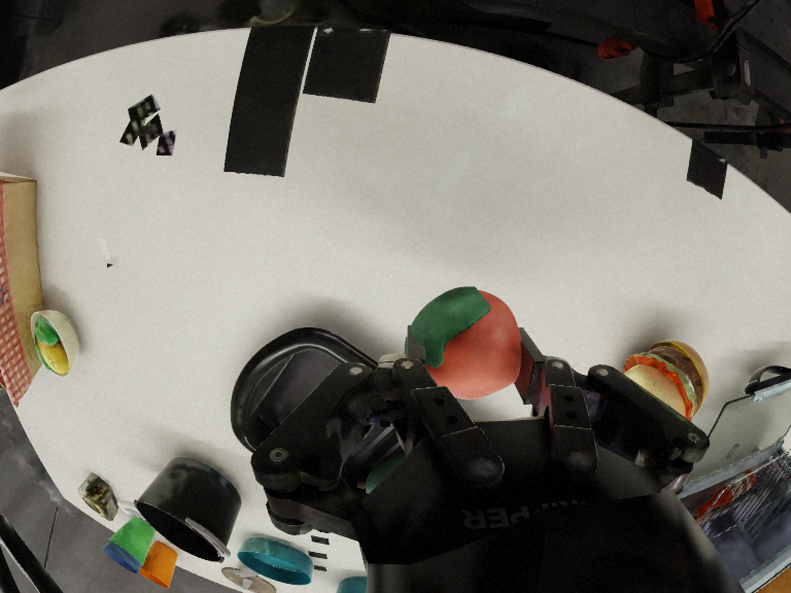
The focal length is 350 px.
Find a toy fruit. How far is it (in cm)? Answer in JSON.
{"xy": [479, 335], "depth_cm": 13.5}
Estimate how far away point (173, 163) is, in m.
0.214
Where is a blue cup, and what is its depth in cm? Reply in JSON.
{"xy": [135, 567], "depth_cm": 34.2}
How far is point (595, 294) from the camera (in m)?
0.231
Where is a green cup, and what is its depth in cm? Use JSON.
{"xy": [136, 542], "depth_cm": 37.7}
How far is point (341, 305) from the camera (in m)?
0.246
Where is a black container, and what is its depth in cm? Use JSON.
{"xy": [197, 492], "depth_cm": 28.2}
